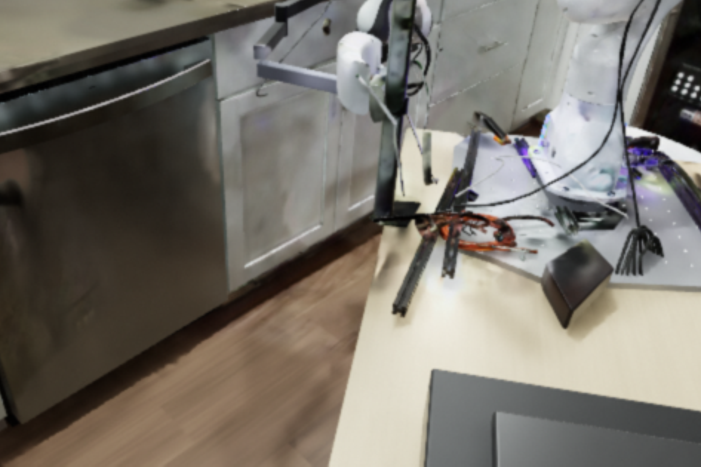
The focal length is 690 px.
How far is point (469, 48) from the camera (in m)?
2.309
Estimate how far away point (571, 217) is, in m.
1.205
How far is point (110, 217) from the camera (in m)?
1.524
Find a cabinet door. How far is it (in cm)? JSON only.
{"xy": [261, 148], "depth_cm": 180.6}
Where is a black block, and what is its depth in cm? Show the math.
Location: (590, 275)
Opposite edges: (551, 260), (592, 301)
Apparent span = sqrt((592 - 551)**2 + (301 - 260)**2) = 58 px
Actual span ~ 8.3 cm
Distance = focal length * actual span / apparent span = 690 * 8.3 / 58 = 98.7 cm
